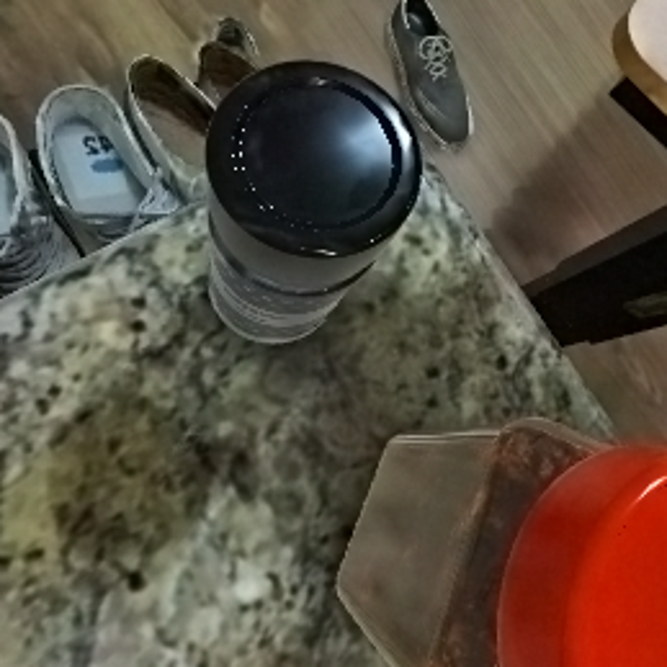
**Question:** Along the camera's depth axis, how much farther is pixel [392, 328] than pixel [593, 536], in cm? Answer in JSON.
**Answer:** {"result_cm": 15.2}

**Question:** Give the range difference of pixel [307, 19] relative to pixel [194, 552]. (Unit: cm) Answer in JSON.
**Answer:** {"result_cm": 96.0}

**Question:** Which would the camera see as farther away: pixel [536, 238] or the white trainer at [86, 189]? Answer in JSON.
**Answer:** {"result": "pixel [536, 238]"}

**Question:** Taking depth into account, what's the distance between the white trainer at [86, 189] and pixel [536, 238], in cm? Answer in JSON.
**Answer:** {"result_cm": 84.1}

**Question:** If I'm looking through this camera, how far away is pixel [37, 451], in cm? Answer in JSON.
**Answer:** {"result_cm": 22.2}

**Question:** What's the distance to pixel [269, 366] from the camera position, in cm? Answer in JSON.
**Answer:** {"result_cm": 23.5}

